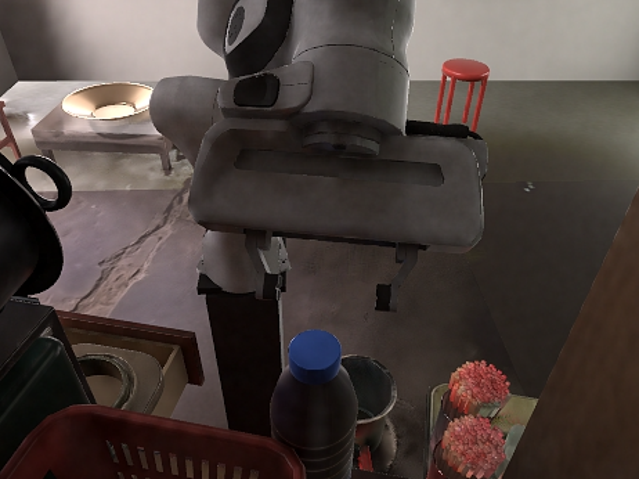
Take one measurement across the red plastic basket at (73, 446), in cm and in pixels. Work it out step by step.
Physical size ≈ 15.8 cm
Edge pixels: (18, 448), (291, 448)
Size in pixels = 291 - 18 = 273 px
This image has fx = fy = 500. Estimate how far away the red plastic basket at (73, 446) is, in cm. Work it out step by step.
Depth = focal length · physical size / size in pixels = 500 · 15.8 / 273 = 28.9 cm
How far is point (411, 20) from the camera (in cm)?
35.9
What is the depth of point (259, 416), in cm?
122.7
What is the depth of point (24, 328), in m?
0.33
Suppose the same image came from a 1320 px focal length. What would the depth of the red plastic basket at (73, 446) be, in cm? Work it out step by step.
Depth = focal length · physical size / size in pixels = 1320 · 15.8 / 273 = 76.4 cm
